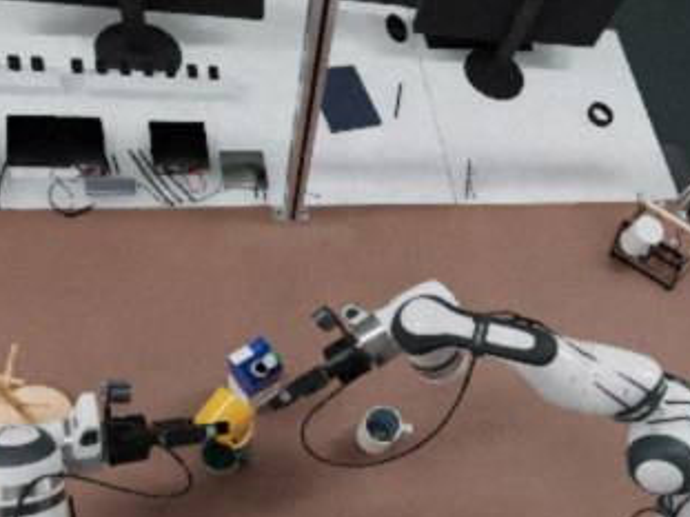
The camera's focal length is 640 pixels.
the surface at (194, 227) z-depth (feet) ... 5
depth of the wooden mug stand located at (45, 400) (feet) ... 4
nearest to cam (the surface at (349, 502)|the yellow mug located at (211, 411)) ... yellow mug located at (211, 411)
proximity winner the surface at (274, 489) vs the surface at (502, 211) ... surface at (274, 489)
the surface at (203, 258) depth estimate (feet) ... 5
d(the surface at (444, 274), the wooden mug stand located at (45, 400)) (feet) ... 3
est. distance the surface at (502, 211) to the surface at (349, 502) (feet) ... 3
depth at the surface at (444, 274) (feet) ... 5
